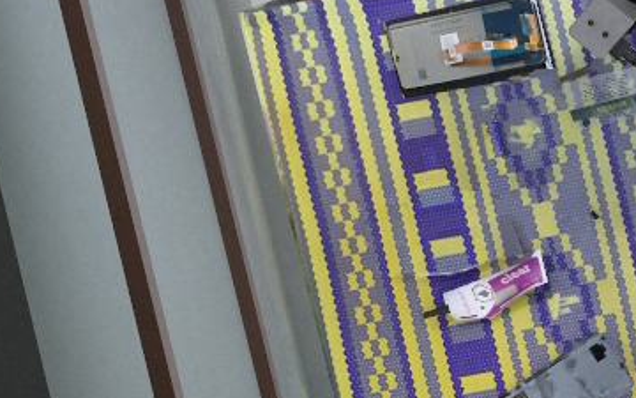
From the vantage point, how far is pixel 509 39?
14.106 ft

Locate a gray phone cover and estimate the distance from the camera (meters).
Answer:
(576, 390), 4.273 meters

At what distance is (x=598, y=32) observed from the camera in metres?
4.114

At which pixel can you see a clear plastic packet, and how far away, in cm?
[619,96], 429.1 cm

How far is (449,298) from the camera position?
4281 millimetres

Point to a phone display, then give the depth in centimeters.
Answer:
(405, 22), 431.3 centimeters

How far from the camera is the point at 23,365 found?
5.097 m

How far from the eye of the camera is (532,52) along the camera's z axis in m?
4.297

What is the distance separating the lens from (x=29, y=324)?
5.101 m

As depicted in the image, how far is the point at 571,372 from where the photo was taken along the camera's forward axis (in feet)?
14.024

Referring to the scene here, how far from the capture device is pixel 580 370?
4.274 meters
